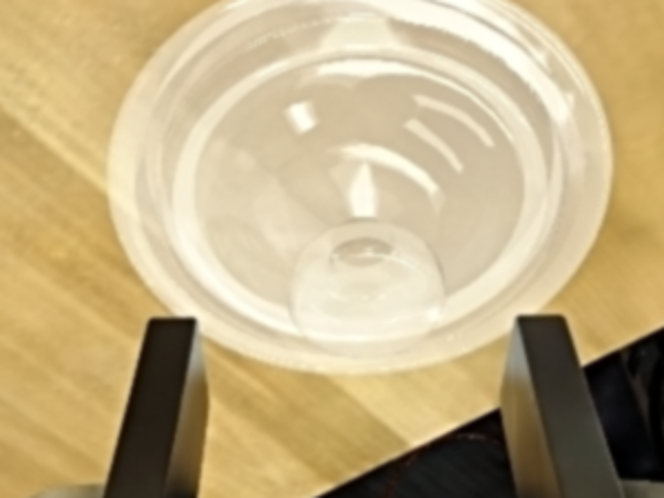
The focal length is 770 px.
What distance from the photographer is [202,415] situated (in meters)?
0.121

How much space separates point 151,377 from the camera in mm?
107

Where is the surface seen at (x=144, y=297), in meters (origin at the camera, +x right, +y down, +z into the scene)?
(-0.042, 0.010, 0.174)

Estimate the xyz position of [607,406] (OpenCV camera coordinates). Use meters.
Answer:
(0.158, 0.088, 0.459)

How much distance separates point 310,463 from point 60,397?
67 mm

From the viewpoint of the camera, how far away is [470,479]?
150.7 centimetres

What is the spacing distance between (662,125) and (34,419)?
0.534 feet

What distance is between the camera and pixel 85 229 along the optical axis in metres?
0.161

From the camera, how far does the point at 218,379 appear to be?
19.2cm

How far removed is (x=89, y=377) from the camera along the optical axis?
19.1 centimetres

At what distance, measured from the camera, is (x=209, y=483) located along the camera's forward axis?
0.219 metres

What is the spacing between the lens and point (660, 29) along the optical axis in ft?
0.439

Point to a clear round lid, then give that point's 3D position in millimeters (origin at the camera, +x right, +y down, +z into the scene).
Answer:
(430, 147), at (16, -17, 128)
